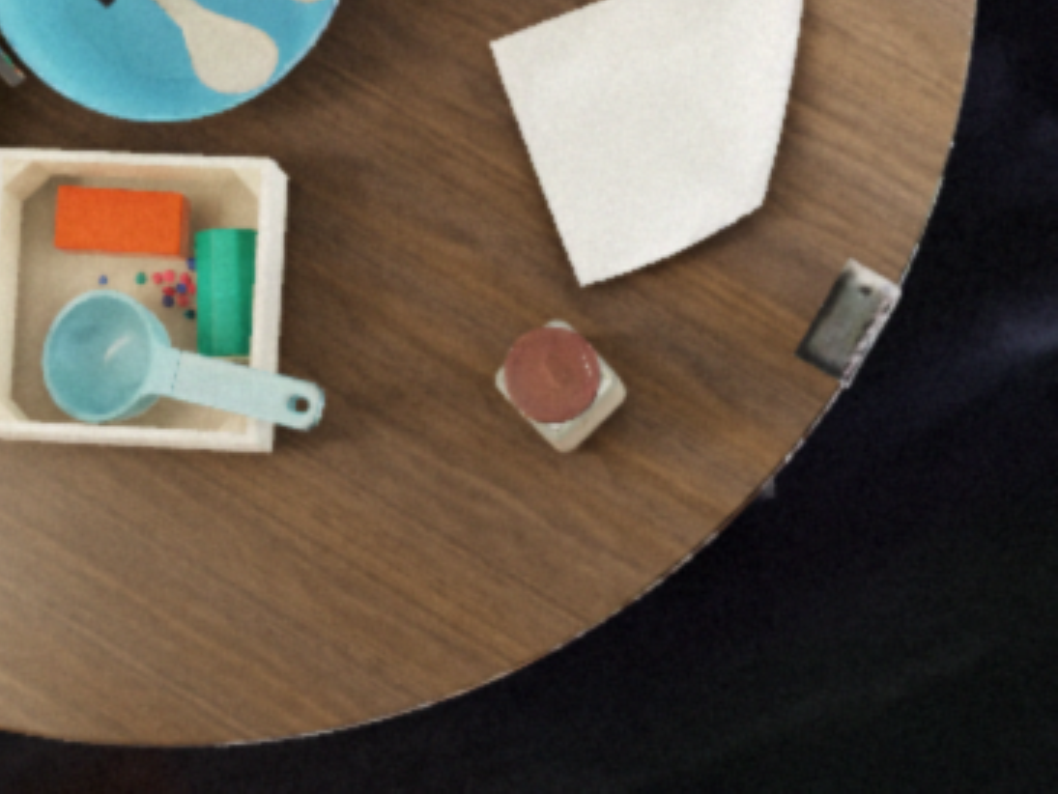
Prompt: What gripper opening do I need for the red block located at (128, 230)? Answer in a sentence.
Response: It measures about 0.1 ft.

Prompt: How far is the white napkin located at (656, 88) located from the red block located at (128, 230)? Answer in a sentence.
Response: I'd say 0.8 ft.

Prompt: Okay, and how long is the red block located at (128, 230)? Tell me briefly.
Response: Looks like 0.2 ft.

